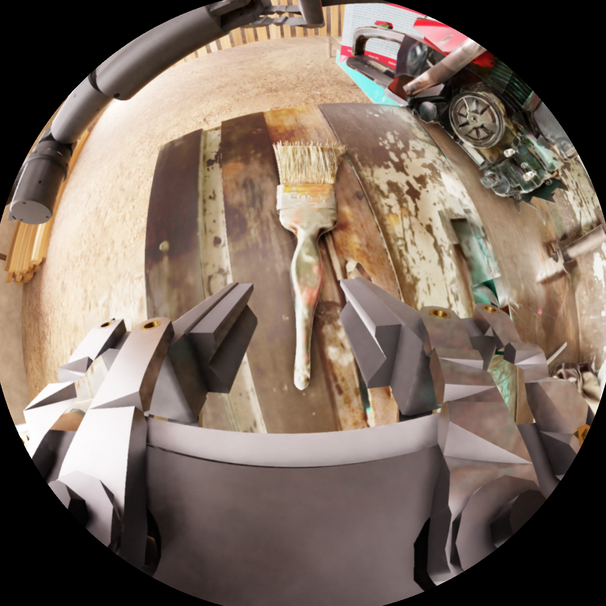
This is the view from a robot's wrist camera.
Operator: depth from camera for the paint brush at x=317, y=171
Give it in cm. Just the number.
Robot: 17.1
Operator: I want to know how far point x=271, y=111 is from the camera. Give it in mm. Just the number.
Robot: 205
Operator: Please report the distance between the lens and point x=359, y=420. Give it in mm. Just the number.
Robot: 155
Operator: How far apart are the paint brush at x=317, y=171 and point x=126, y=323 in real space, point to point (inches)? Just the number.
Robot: 60.8
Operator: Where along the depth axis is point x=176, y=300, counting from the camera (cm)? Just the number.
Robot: 17.0
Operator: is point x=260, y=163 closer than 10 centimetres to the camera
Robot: No.
